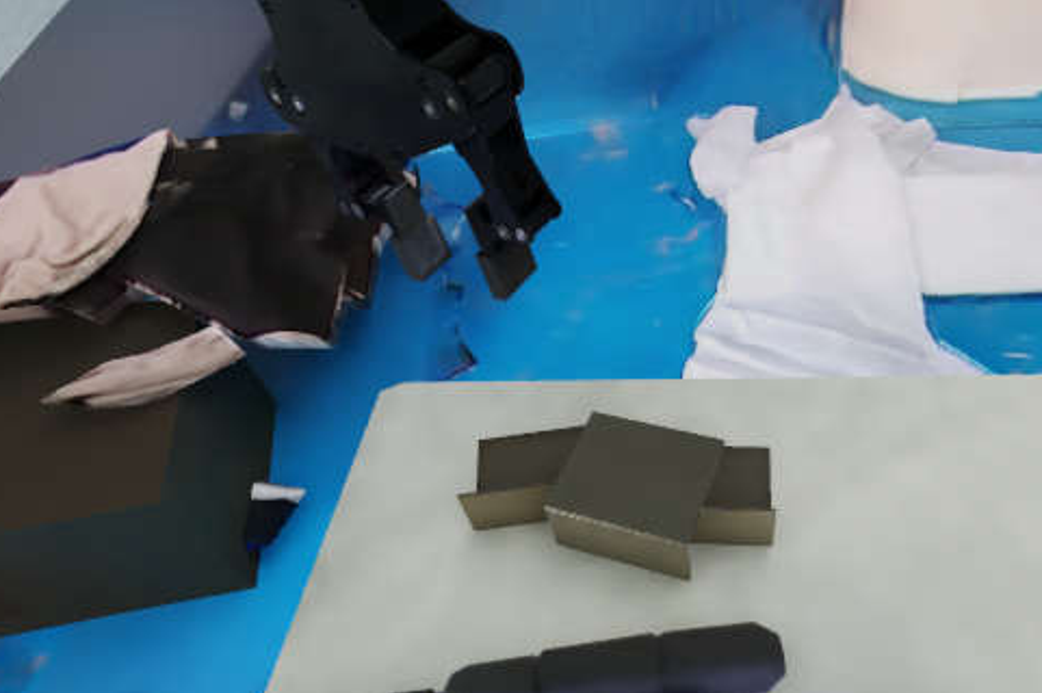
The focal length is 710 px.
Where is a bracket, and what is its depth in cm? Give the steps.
Position in the image: (631, 471)
Edge pixels: (561, 473), (701, 509)
Size in pixels = √((701 − 561)² + (509 − 473)²) = 145 px
Physical size ≈ 7.9 cm
Distance from the camera = focal length × physical size ÷ size in pixels = 710 × 7.9 ÷ 145 = 38.7 cm
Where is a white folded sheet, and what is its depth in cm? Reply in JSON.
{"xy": [988, 215], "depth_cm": 171.2}
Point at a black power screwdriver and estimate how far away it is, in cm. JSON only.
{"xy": [648, 678], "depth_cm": 32.2}
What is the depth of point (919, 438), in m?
0.427
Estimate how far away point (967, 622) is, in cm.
35.6
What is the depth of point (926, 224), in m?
1.714
